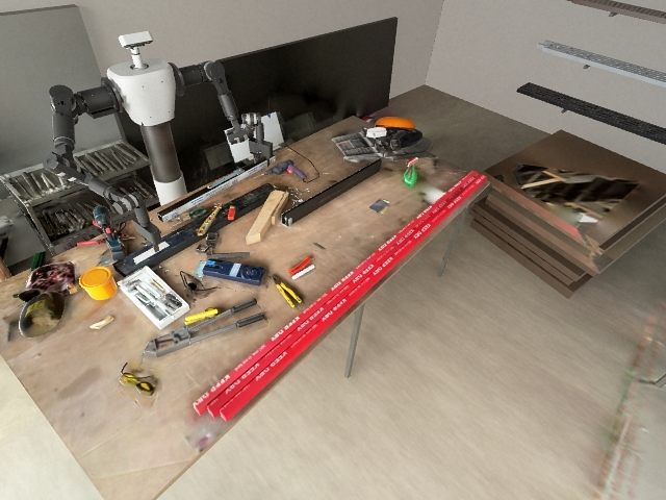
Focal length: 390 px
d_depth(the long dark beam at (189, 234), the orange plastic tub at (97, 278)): 0.31 m
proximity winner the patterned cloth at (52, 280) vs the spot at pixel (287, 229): the patterned cloth at (52, 280)
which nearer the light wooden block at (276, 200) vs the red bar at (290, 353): the red bar
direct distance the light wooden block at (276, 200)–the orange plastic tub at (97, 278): 0.97 m
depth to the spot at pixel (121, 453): 1.29 m
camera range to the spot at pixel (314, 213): 2.26 m
